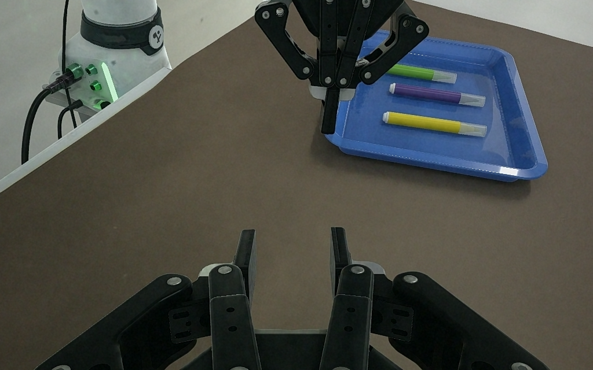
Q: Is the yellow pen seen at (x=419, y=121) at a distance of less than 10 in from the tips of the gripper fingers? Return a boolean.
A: False
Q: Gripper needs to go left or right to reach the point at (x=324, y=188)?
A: Right
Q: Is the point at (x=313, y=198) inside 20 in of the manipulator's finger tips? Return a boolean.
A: True
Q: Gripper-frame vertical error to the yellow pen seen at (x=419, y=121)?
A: Down 1.1 in
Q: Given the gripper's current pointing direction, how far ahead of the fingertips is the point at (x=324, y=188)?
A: About 11.8 in
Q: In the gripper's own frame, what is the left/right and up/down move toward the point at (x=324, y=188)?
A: Right 1.3 in / down 3.3 in
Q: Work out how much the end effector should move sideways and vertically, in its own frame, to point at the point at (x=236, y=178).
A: Left 2.6 in / down 2.9 in
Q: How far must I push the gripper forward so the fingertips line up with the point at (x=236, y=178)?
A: About 12.0 in
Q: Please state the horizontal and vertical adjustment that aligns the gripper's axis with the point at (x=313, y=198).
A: Right 0.8 in / down 3.5 in
